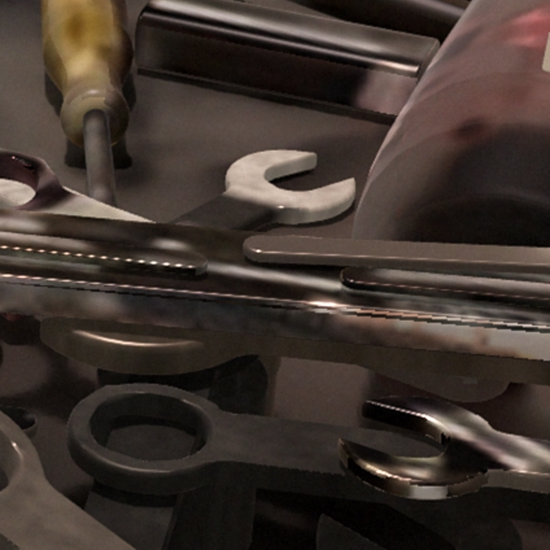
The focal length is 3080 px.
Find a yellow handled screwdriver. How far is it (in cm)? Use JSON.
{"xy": [103, 35], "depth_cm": 73.8}
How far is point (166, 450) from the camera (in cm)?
53.7
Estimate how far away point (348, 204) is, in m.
0.706
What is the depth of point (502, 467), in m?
0.522
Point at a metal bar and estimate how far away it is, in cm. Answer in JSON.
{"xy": [183, 46], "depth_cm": 75.8}
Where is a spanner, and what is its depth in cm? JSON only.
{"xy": [14, 528], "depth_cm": 49.3}
